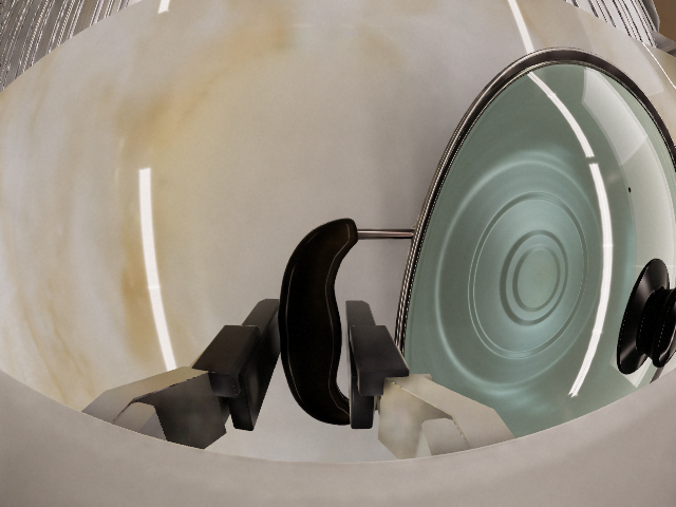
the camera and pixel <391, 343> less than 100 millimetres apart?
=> Yes
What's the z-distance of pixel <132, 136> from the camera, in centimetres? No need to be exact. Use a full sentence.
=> The camera sees pixel <132, 136> at a depth of 17 centimetres.
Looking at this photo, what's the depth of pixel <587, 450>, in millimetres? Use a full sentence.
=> Pixel <587, 450> sits 18 millimetres from the camera.
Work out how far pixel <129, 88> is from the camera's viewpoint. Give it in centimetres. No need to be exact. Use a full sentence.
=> In this image, the depth of pixel <129, 88> is roughly 17 centimetres.
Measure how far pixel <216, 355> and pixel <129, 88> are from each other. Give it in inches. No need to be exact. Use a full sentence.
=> The actual distance between pixel <216, 355> and pixel <129, 88> is close to 9 inches.
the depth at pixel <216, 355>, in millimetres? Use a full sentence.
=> From the lens, pixel <216, 355> is about 61 millimetres away.
